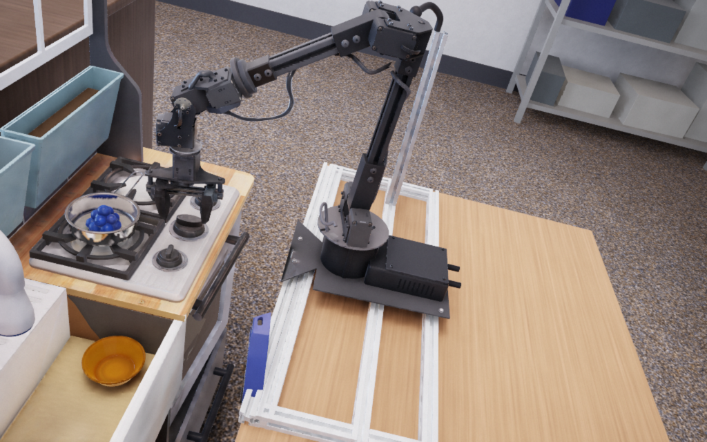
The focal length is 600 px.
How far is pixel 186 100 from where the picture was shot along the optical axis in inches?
27.95

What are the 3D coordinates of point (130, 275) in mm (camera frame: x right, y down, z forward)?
(-304, 75, 817)

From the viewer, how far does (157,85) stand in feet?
8.20

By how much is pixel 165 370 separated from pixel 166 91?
6.321 ft

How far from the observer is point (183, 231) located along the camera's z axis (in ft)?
2.96

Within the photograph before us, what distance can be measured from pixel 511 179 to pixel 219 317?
1.64 m

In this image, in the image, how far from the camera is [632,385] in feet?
2.87

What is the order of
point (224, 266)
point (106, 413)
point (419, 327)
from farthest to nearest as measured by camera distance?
1. point (224, 266)
2. point (419, 327)
3. point (106, 413)

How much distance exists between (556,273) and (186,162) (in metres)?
0.67

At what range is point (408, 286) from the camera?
869 mm

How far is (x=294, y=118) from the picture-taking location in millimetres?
2523

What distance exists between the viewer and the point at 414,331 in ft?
2.85

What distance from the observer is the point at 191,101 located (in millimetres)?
712

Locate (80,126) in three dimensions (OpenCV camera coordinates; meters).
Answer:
(-0.400, -0.139, 0.878)

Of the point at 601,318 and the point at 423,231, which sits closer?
the point at 601,318

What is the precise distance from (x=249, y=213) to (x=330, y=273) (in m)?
1.08

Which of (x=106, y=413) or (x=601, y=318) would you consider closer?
(x=106, y=413)

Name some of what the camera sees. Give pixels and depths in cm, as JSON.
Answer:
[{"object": "stove knob", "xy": [188, 227], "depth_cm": 91.0}, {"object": "orange bowl", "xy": [113, 367], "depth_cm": 81.5}, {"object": "silver metal pan", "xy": [88, 205], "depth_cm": 87.0}, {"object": "oven door", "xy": [214, 376], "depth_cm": 124.9}]
